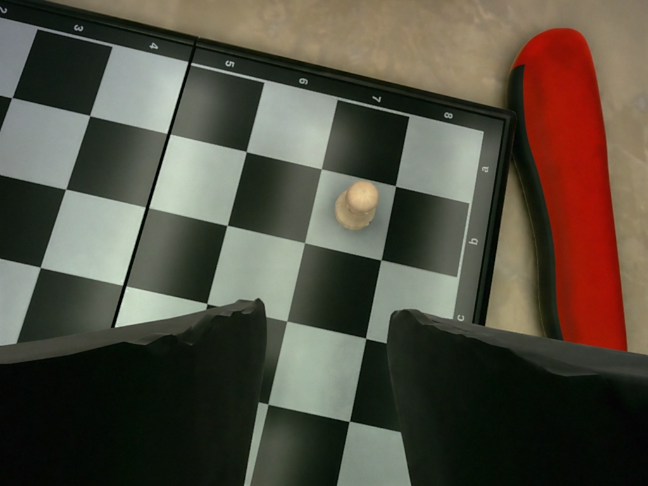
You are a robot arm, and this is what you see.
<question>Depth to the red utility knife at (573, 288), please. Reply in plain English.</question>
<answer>Somewhere near 17.4 centimetres.</answer>
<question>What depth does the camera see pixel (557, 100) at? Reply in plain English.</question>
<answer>Roughly 18.5 centimetres from the viewpoint.</answer>
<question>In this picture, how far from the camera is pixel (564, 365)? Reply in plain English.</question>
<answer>Close to 3.2 centimetres.</answer>
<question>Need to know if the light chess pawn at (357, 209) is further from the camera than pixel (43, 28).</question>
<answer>no</answer>
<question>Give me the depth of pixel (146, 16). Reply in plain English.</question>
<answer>The depth is 19.4 centimetres.</answer>
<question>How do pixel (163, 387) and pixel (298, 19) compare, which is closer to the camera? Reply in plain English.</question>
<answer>pixel (163, 387)</answer>
